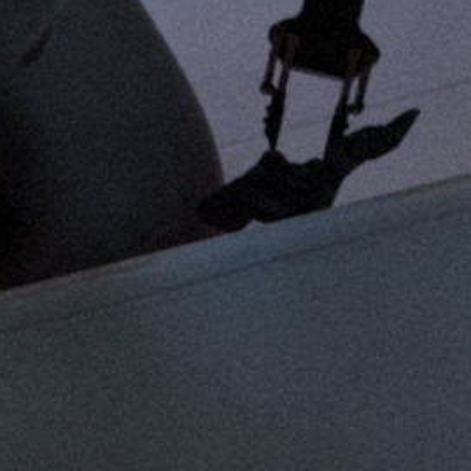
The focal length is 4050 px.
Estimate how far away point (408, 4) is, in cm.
390.1
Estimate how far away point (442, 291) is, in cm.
311.1
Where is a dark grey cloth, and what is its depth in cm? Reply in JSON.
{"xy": [235, 203], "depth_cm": 324.3}
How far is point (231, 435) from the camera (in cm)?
299.2
